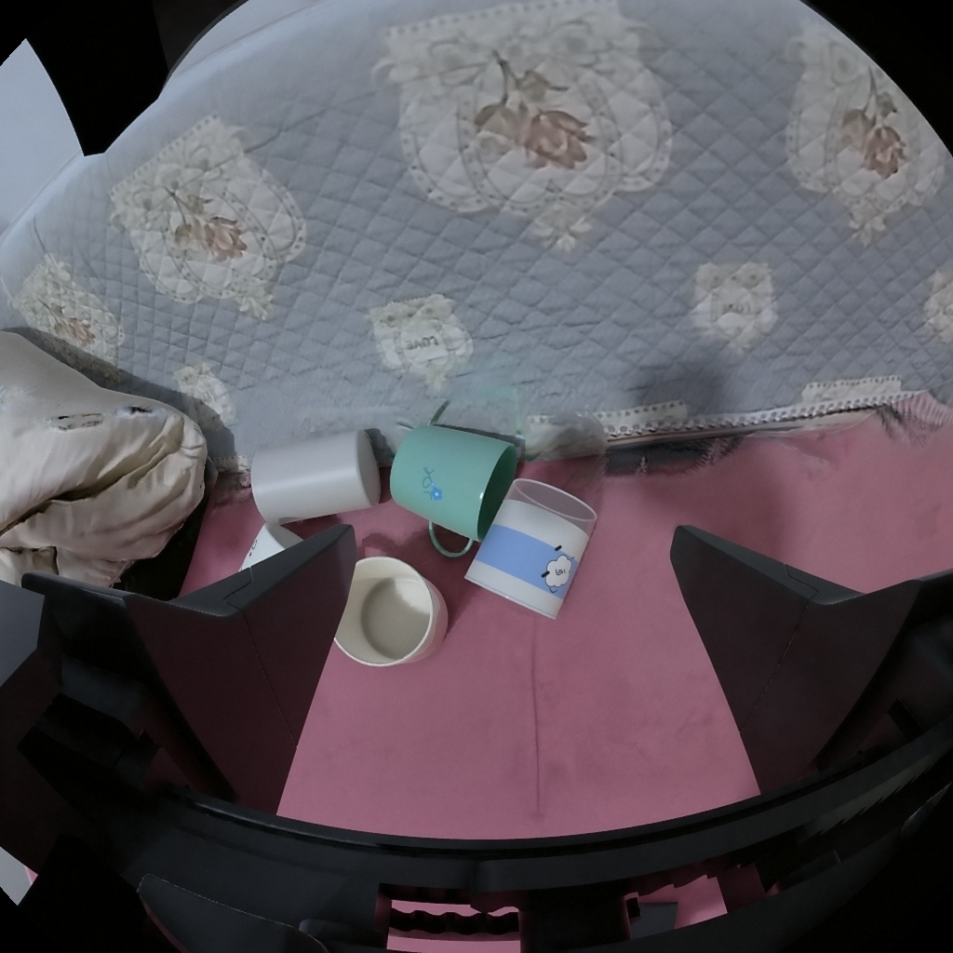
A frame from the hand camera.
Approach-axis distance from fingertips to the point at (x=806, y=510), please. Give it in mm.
204
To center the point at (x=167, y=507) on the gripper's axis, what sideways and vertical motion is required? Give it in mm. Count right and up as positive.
[-338, -108]
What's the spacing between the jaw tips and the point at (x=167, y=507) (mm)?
428
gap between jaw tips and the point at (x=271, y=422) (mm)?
415
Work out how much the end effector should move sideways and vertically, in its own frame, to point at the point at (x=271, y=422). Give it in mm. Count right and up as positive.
[-241, -45]
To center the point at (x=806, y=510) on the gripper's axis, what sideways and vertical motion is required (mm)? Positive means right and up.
[307, -93]
